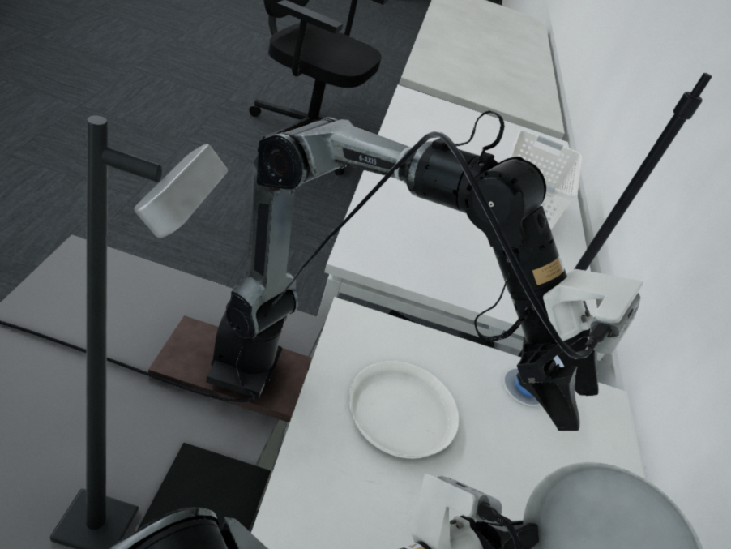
In this image, the depth of the coaster at (508, 379) is roughly 108.3 cm.
The camera sees the point at (525, 288) at a depth of 38.4 cm.
The distance between the camera and the white oval dish at (395, 412) comes out to 96.2 cm.
The distance from the camera to the basket at (556, 190) is 138.4 cm.
From where the picture was taken, the point at (140, 404) is about 90.9 cm away.
Seen from the camera, the point at (211, 459) lies at a depth of 86.6 cm.
In camera coordinates, the point at (67, 336) has a depth of 96.8 cm.
Between the point at (480, 180) and the point at (346, 533), the one closer to the camera is the point at (480, 180).
